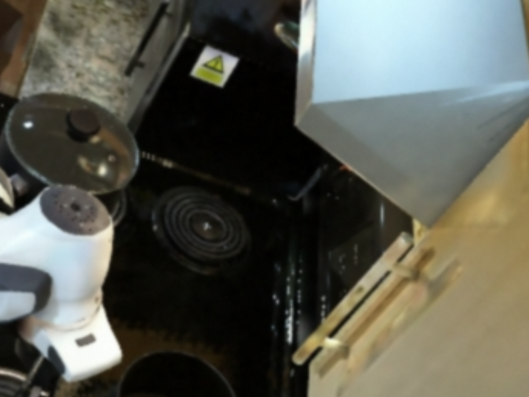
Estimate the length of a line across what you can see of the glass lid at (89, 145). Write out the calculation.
Real size ≈ 20.4 cm
Endpoints: (6, 128), (138, 155)
Size in the image = √((138 − 6)² + (155 − 128)²) = 135 px
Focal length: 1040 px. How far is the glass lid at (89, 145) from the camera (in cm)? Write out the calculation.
Depth = focal length × real size / size in the image = 1040 × 20.4 / 135 = 157.2 cm
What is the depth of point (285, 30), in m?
1.815
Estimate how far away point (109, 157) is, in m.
1.616
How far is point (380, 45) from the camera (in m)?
0.883
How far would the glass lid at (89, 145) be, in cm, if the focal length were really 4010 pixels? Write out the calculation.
Depth = focal length × real size / size in the image = 4010 × 20.4 / 135 = 606.0 cm
